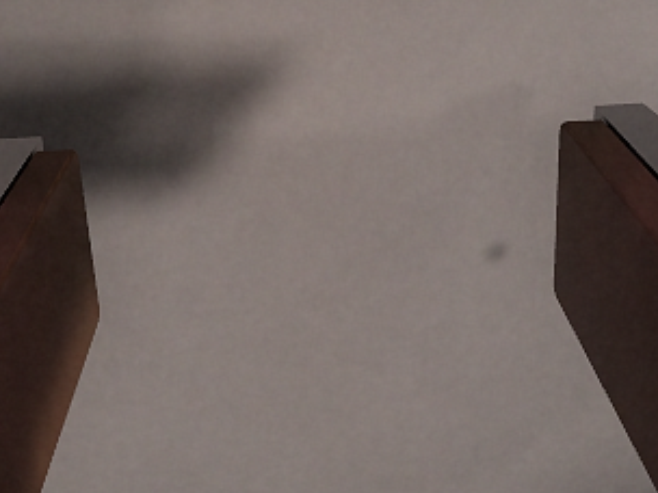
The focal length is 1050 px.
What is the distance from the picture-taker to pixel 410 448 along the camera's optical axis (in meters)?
0.15

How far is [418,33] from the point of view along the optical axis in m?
0.09

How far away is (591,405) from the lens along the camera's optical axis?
0.15 metres

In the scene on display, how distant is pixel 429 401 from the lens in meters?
0.14

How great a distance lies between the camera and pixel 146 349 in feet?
0.41

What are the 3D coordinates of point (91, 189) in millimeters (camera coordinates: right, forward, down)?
(-23, 103, -6)

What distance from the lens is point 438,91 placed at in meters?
0.10

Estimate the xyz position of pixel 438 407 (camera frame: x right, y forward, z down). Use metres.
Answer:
(0.015, 0.143, 0.021)

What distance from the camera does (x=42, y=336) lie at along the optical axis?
6.8 cm

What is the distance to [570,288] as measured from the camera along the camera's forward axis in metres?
0.08

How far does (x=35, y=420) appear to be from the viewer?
6.5 cm

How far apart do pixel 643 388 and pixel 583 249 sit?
1.4 cm

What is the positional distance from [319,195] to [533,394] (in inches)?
2.04

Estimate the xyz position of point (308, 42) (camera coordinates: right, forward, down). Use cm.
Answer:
(-0.2, 9.2, -1.8)
